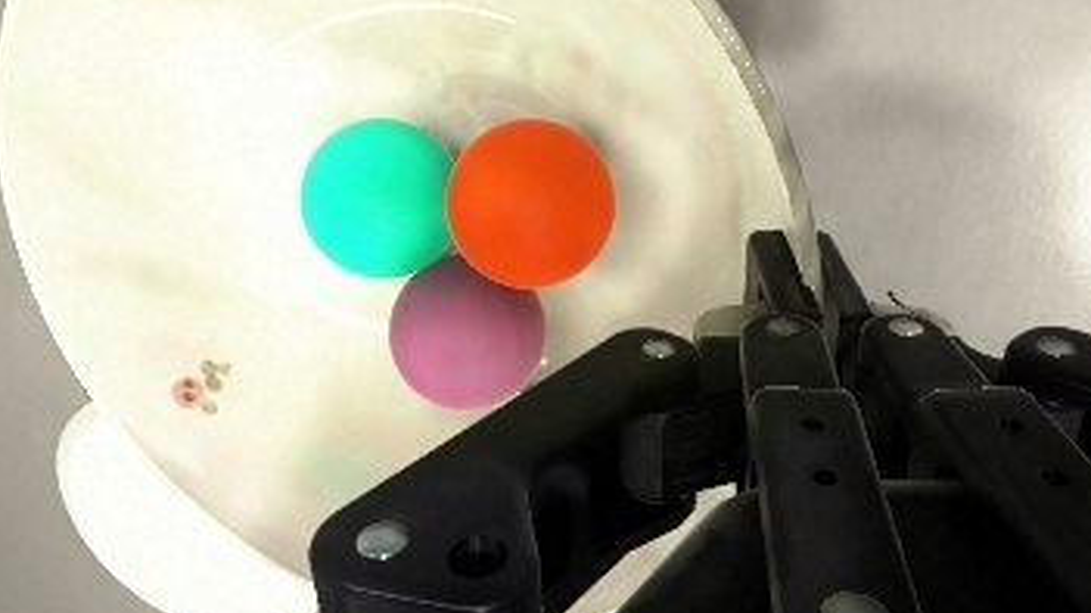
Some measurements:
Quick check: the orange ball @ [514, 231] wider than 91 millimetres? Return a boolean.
False
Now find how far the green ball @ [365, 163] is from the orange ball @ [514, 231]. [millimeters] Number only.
40
